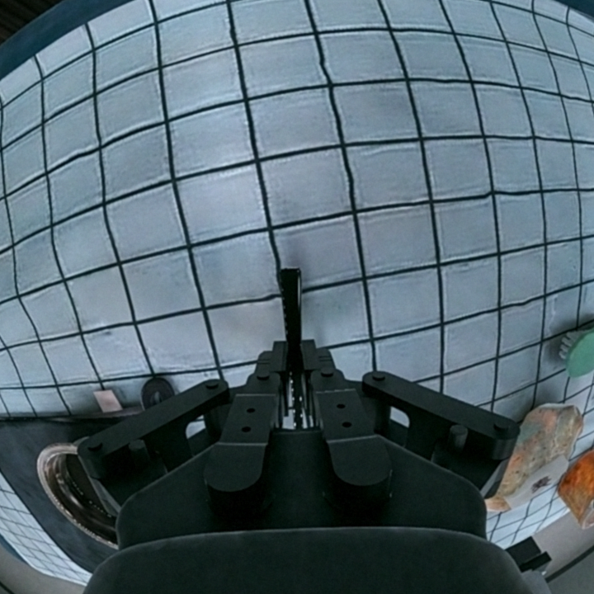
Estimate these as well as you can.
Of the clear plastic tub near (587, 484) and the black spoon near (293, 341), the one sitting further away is the clear plastic tub.
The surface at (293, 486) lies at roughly 2.4 in from the camera.
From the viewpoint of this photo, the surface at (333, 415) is 3.1 in away.
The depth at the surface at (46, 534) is 9.6 in.
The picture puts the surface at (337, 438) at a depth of 2.8 in.
